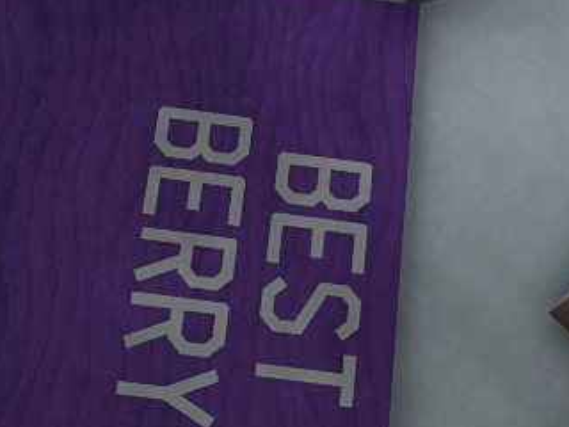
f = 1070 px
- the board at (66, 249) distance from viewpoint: 9.6 inches.
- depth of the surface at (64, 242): 9.6 inches.
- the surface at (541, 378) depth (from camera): 9.9 inches.
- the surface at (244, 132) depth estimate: 10.1 inches.
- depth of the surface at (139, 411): 9.2 inches.
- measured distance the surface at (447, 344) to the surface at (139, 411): 2.9 inches.
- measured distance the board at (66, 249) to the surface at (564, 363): 4.7 inches.
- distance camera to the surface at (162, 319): 9.5 inches.
